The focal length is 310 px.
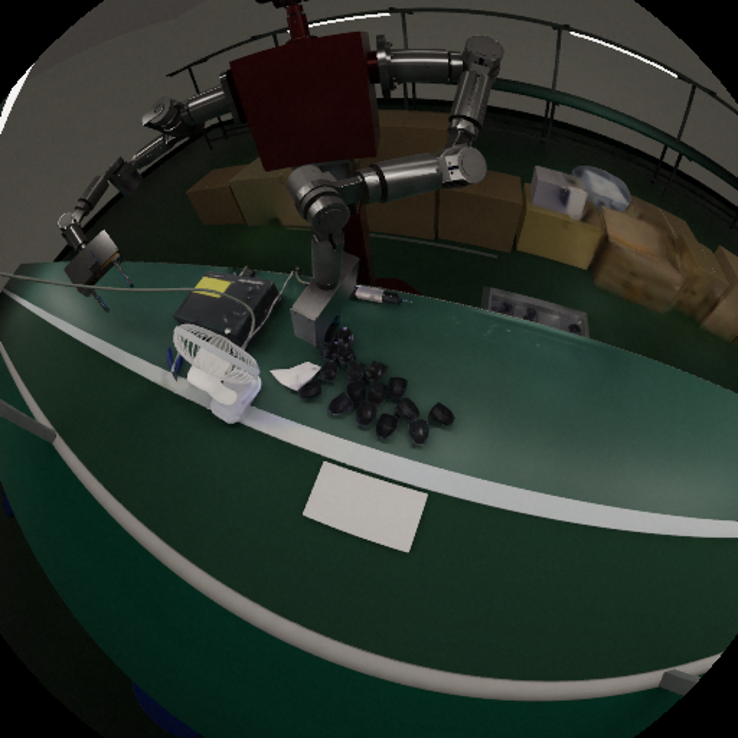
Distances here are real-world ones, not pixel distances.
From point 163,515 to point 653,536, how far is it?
0.973m

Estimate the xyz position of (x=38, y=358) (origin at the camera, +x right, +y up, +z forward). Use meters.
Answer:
(-1.462, 0.048, 0.824)

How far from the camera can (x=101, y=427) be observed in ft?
2.010

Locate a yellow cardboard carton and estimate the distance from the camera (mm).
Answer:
(562,238), 1566 mm

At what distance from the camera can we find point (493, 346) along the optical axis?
59.8 cm

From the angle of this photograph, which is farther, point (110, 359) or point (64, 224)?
point (110, 359)

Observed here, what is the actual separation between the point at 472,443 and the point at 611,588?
40.2cm

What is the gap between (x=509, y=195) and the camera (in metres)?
1.506

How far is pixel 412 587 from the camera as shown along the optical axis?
406mm

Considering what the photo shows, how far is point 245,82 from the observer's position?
402 mm

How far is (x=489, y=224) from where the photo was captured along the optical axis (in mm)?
1665

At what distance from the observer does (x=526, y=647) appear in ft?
1.044

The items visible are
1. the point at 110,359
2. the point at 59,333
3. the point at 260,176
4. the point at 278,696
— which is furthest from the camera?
the point at 260,176

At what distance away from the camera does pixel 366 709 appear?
0.951ft

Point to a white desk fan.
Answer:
[238, 387]

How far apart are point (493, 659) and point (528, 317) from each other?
0.970m

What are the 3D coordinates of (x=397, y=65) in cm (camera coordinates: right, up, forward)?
(5.5, 59.4, 40.5)

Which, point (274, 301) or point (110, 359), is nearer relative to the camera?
point (274, 301)

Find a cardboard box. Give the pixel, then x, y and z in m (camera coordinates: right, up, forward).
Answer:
[652, 261], at (1.648, 0.625, 1.213)

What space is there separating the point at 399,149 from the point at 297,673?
2.058 meters
